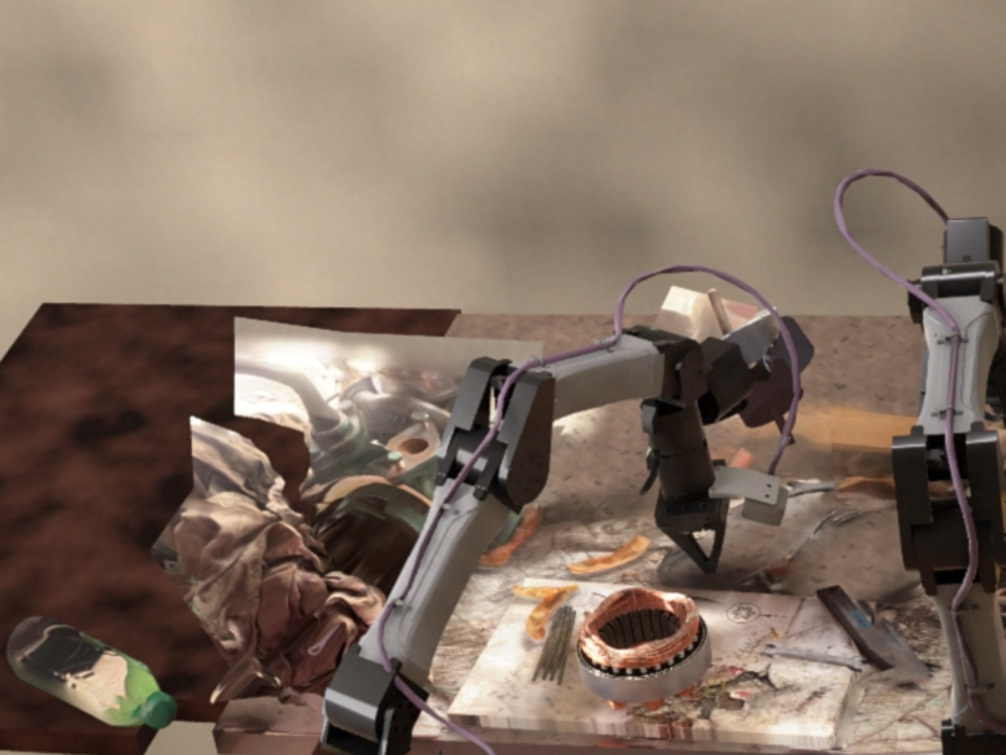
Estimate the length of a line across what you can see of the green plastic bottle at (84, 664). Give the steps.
Physical span ≈ 7.1 cm
Edge pixels: (66, 701), (97, 639)
Span in the image = √((97 − 66)² + (701 − 639)²) = 69 px
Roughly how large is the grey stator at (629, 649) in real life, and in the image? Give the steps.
Physical span ≈ 13.5 cm
Edge pixels: (576, 649), (712, 649)
Span in the image = 712 − 576 = 136 px
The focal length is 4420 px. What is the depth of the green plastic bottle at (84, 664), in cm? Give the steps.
Distance = focal length × physical span / span in the image = 4420 × 7.1 / 69 = 454.8 cm
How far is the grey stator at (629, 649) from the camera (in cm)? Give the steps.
Distance = focal length × physical span / span in the image = 4420 × 13.5 / 136 = 438.8 cm
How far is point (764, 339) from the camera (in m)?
4.707
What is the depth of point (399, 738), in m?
4.197
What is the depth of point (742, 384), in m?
4.490
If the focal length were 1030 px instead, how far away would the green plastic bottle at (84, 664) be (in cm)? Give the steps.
Distance = focal length × physical span / span in the image = 1030 × 7.1 / 69 = 106.0 cm
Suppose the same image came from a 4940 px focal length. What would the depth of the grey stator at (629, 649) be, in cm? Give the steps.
Distance = focal length × physical span / span in the image = 4940 × 13.5 / 136 = 490.4 cm
